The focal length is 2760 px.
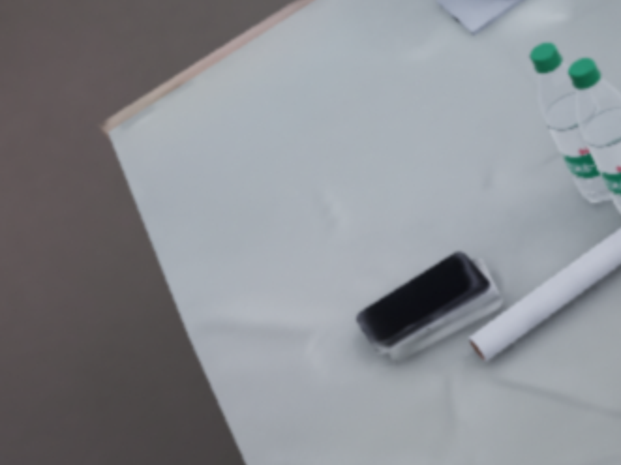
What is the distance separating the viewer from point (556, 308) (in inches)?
125.66

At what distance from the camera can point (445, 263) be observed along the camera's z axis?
10.828ft

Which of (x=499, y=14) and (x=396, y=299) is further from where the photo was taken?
(x=499, y=14)

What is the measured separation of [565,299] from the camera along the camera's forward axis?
125.60 inches

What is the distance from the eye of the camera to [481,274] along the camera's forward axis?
3.258m

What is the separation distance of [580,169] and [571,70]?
0.169 meters

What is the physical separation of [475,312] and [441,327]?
4.3cm

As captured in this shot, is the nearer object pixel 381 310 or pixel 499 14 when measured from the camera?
pixel 381 310

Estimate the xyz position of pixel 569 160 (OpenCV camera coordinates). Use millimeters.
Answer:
(308, -86, 3273)

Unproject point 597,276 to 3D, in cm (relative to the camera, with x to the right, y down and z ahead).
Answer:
(33.3, 5.1, 319.7)

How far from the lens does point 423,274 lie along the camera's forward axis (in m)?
3.303

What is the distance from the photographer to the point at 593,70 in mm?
3138

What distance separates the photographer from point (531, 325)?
10.452 feet

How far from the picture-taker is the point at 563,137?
3.245 m

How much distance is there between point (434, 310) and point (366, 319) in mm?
89

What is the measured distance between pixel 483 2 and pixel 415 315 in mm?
620
